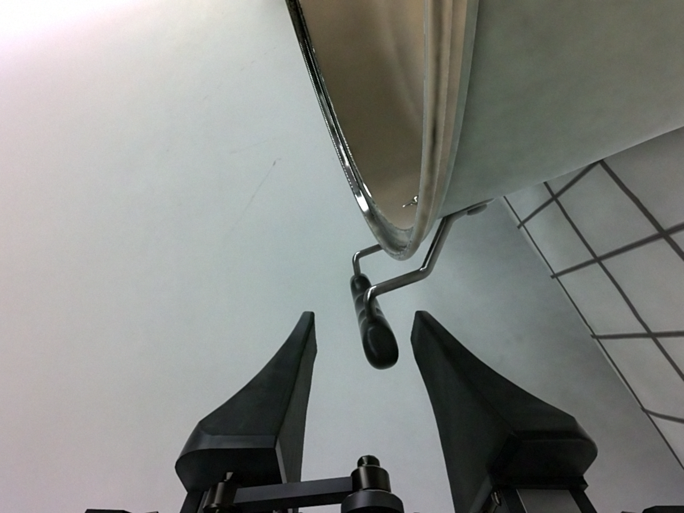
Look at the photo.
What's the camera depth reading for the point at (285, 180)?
0.29 m
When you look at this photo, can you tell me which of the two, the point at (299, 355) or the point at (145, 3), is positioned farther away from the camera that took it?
The point at (145, 3)
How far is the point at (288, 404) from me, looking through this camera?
0.07 m
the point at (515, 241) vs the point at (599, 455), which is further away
The point at (515, 241)
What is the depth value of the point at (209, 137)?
0.33 m
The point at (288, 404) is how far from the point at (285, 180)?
0.25 m
